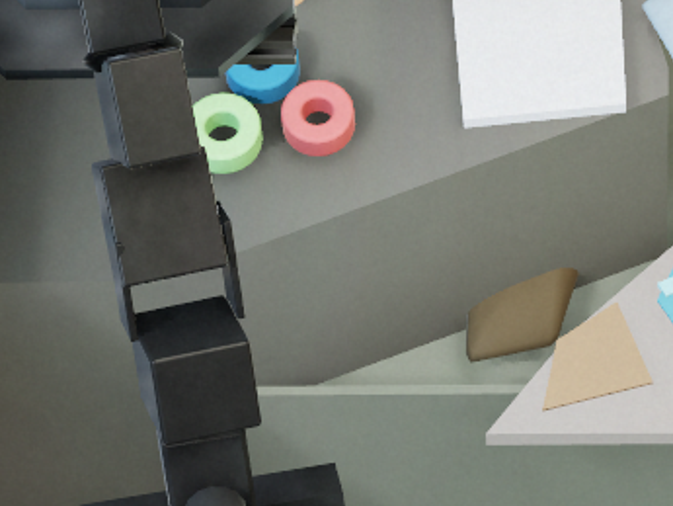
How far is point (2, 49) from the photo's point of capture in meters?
2.191

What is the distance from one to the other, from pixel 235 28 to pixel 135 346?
0.296 meters

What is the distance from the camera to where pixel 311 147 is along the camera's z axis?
244.4 centimetres

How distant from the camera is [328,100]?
2.450 m

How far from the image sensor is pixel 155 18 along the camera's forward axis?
6.189 feet

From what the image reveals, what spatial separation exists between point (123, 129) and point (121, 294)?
0.219 ft

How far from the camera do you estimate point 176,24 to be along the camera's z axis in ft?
7.192

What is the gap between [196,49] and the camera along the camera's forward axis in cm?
218.6

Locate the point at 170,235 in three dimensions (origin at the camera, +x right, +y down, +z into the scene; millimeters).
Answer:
(-61, -6, 1900)

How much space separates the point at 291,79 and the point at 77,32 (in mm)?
282

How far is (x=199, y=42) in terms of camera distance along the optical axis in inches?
86.11

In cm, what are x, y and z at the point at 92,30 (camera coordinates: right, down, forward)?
(-8.9, -8.2, 188.5)

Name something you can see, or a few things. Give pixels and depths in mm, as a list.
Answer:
- red toy ring (301, 100): 2450 mm

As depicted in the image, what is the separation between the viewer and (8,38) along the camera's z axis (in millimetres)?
2193
